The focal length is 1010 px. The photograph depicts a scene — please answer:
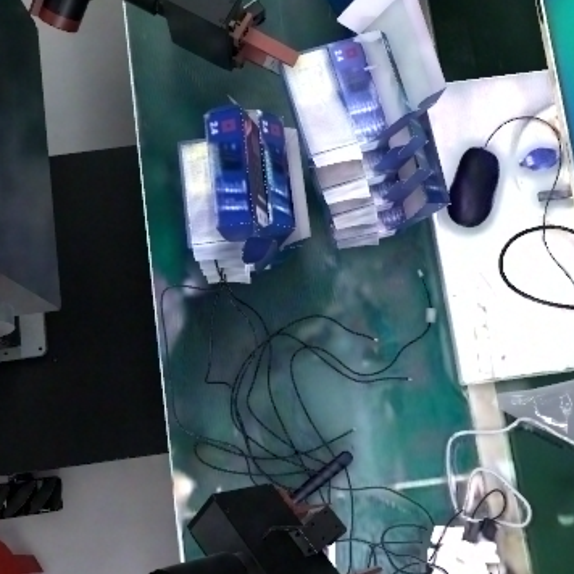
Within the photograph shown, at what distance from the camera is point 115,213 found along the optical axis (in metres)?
1.823

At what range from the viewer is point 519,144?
1.332m

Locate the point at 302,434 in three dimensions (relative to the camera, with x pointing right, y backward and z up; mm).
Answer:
(20, -1333, -191)

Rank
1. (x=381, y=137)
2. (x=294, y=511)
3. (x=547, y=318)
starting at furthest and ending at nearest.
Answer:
(x=547, y=318) → (x=381, y=137) → (x=294, y=511)

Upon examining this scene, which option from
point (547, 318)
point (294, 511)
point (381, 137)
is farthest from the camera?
point (547, 318)

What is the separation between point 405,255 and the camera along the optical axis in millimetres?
1370

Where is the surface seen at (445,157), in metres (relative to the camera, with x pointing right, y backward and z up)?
(0.211, -1.332, 0.173)

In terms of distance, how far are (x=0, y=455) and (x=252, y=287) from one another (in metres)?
0.657

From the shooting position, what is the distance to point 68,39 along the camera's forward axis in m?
2.194

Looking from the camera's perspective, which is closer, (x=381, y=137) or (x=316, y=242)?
(x=381, y=137)

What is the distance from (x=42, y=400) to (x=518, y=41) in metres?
0.995

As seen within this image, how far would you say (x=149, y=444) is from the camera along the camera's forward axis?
5.768 ft

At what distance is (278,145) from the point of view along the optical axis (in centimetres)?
115.3

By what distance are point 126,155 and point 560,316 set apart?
0.888 m

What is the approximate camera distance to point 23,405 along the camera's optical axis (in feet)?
5.810

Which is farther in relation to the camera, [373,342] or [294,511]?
[373,342]

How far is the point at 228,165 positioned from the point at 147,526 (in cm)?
110.5

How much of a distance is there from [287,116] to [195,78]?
14.2 centimetres

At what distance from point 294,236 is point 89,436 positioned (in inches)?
27.07

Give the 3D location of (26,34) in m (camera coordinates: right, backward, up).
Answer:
(-0.250, -0.959, 0.242)

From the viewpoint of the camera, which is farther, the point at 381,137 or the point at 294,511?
the point at 381,137

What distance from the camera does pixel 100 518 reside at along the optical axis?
2029mm

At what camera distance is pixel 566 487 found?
1.319 m
